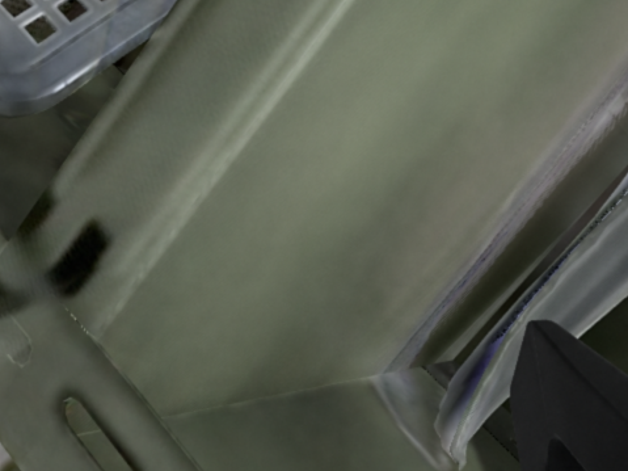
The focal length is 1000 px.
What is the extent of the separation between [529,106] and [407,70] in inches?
4.01

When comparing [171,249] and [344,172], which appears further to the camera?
[344,172]

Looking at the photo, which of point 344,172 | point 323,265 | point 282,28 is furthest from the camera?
point 323,265

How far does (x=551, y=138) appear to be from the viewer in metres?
0.37

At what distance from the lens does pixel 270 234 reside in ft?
0.79

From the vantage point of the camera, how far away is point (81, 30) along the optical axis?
383mm

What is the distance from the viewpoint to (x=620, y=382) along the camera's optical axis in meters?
0.11

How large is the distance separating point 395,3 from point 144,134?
0.06 m

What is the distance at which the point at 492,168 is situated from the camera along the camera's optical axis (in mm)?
341

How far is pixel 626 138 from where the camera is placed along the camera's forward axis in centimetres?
46.8

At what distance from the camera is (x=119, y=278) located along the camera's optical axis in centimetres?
20.5

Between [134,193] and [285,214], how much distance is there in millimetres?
45

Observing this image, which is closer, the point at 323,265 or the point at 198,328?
the point at 198,328

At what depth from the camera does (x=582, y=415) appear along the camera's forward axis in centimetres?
11.1

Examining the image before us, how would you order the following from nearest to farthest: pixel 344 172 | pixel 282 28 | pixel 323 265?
pixel 282 28 → pixel 344 172 → pixel 323 265

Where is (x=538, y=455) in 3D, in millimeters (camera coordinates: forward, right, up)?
(125, 27, -27)

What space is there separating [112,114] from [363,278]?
0.439ft

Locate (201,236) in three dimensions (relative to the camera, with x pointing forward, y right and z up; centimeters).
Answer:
(21.2, -2.4, 0.0)

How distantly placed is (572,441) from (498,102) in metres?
0.20

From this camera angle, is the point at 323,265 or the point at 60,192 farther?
the point at 323,265

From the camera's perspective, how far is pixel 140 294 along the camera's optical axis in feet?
0.69

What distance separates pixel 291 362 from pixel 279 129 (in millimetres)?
138

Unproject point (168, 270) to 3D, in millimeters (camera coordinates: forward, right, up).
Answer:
(212, -31, -8)
